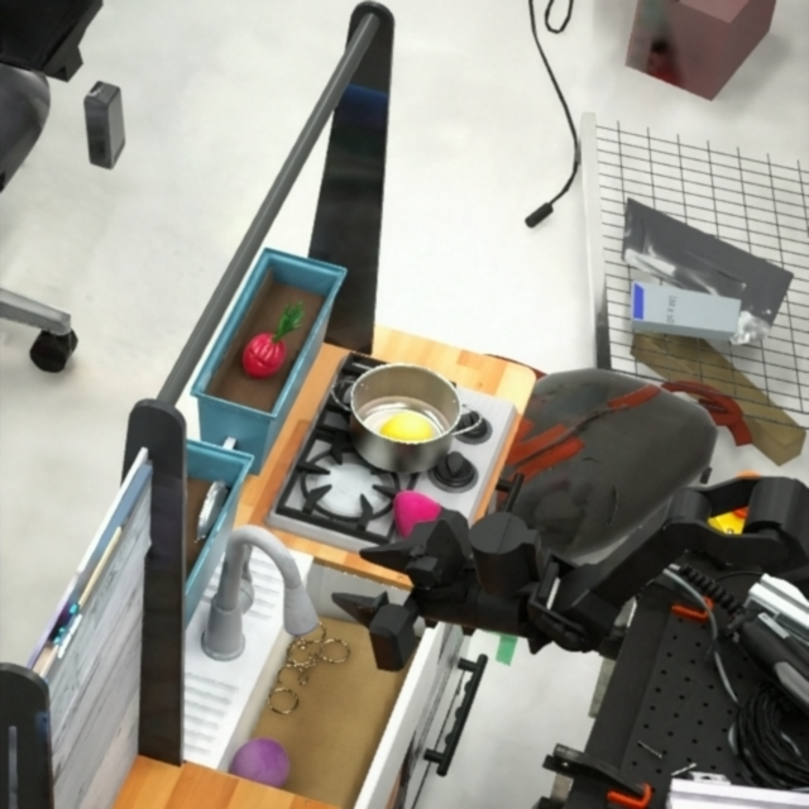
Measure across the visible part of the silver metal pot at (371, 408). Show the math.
True size ≈ 13.7 cm
Opposite edges: (364, 374), (443, 458)
Size in pixels = √((443 - 364)² + (458 - 374)²) = 115 px
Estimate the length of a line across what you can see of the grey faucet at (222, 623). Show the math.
True size ≈ 3.9 cm
Opposite edges: (207, 621), (242, 627)
Size in pixels = √((242 - 207)² + (627 - 621)²) = 36 px
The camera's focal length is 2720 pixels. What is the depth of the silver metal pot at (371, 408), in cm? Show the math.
Distance = focal length × true size / size in pixels = 2720 × 13.7 / 115 = 324.0 cm
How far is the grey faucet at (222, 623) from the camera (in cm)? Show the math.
Distance = focal length × true size / size in pixels = 2720 × 3.9 / 36 = 294.7 cm
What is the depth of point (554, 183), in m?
4.50
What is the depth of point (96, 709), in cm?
262.4
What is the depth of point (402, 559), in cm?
276.3
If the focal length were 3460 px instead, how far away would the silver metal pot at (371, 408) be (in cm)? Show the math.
Distance = focal length × true size / size in pixels = 3460 × 13.7 / 115 = 412.2 cm
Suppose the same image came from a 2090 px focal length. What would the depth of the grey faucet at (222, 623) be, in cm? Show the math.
Distance = focal length × true size / size in pixels = 2090 × 3.9 / 36 = 226.4 cm
